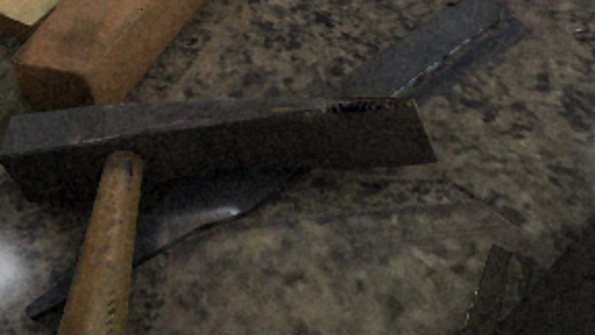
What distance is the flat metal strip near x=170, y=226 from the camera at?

322 mm

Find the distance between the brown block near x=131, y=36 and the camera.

370 mm

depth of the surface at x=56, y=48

364 mm

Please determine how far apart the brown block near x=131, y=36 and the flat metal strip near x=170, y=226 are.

100 mm

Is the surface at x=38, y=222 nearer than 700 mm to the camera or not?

yes

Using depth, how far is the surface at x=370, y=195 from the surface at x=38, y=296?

135 mm

